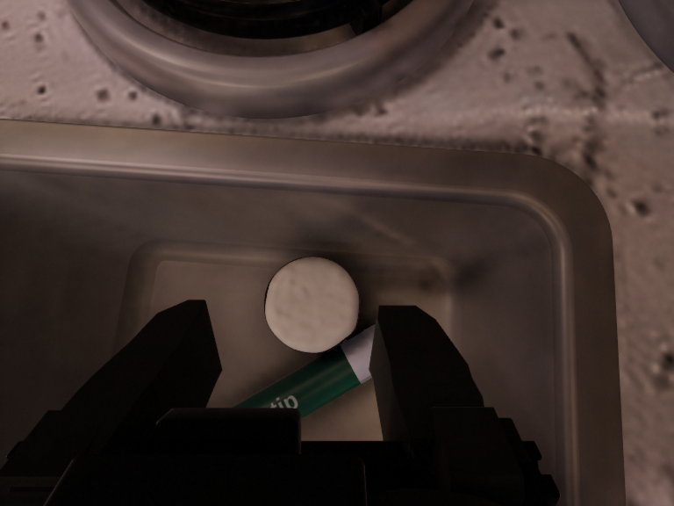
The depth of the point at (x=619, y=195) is 0.101 metres.
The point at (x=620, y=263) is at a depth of 0.097 metres.
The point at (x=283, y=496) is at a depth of 0.032 metres.
